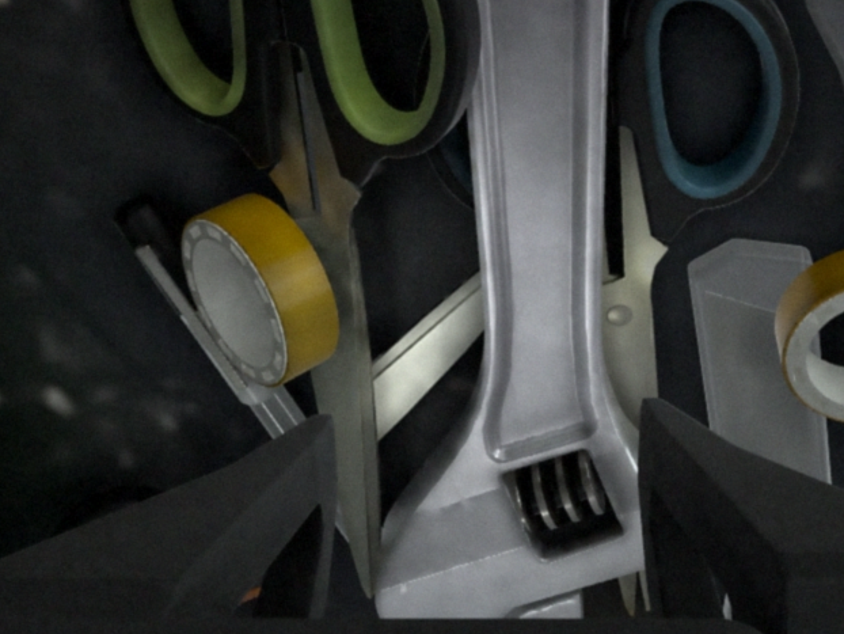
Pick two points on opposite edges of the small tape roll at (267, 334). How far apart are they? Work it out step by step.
Physical size ≈ 3.4 cm
Edge pixels: (219, 206), (302, 372)
Size in pixels = sqrt((302 - 219)^2 + (372 - 206)^2) = 186 px
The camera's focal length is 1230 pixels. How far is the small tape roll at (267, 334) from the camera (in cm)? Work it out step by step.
Depth = focal length * physical size / size in pixels = 1230 * 3.4 / 186 = 22.5 cm
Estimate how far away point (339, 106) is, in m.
0.21
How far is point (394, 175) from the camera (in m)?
0.24
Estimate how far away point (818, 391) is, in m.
0.24
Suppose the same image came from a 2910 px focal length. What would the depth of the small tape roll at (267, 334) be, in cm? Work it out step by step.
Depth = focal length * physical size / size in pixels = 2910 * 3.4 / 186 = 53.2 cm
